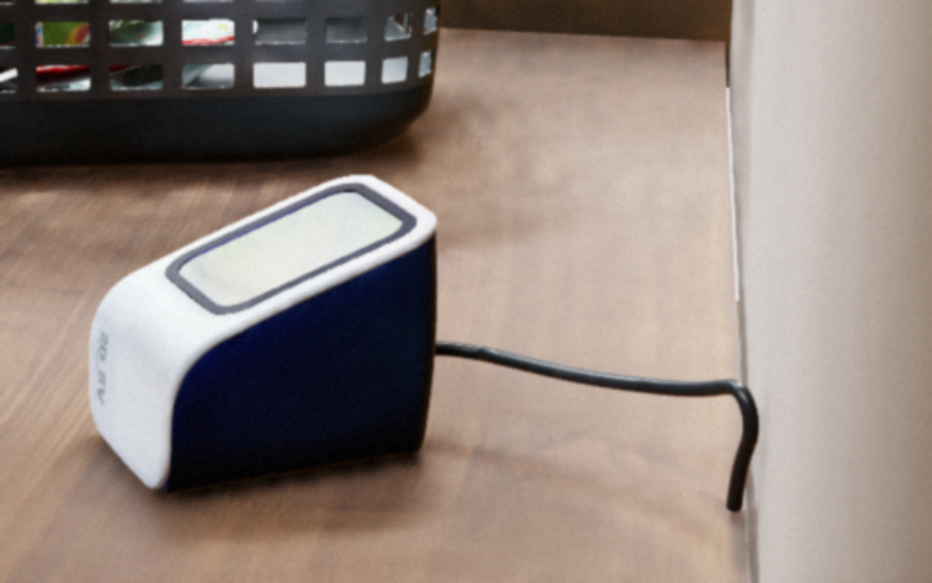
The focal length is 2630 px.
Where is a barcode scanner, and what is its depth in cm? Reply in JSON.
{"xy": [182, 346], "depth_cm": 90.0}
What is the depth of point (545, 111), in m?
1.503
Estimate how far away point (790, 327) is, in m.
0.734
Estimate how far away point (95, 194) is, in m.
1.308
